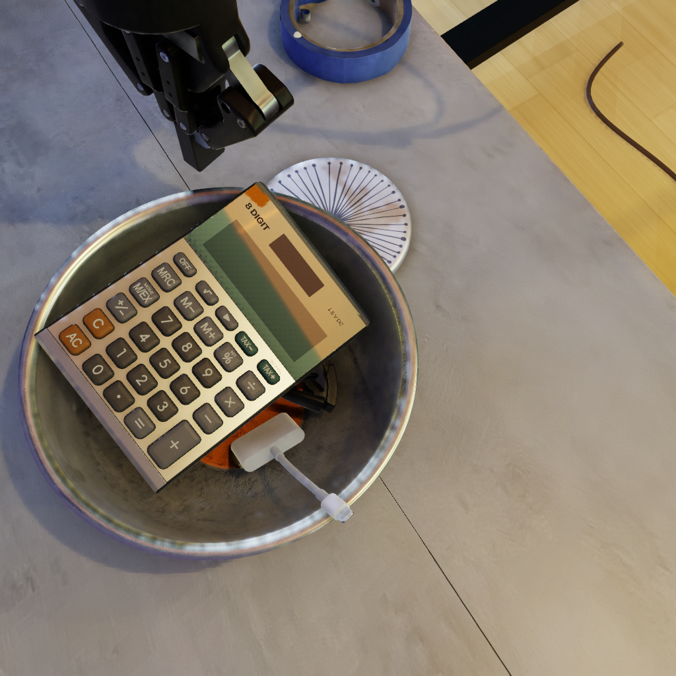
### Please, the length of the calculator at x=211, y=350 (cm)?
It's about 14.3 centimeters long.

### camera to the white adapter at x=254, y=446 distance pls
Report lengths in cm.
That's 41.0 centimeters.

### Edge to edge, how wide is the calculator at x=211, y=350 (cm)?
Looks like 10.0 centimeters.

